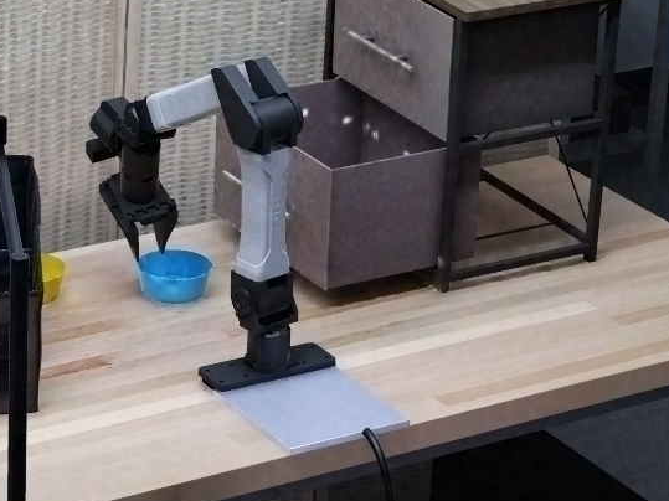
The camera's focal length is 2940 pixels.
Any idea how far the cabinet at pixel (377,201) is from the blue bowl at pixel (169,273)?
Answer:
1.2 feet
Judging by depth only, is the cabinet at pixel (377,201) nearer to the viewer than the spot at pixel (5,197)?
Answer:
no
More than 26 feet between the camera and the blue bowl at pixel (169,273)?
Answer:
no
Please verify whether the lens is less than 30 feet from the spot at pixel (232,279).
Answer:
yes
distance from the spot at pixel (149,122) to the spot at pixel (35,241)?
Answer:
0.8 feet
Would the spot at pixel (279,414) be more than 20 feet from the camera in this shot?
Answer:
no
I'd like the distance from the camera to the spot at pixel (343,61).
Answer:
15.5 feet
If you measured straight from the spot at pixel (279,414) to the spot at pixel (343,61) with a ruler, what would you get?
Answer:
2.6 feet
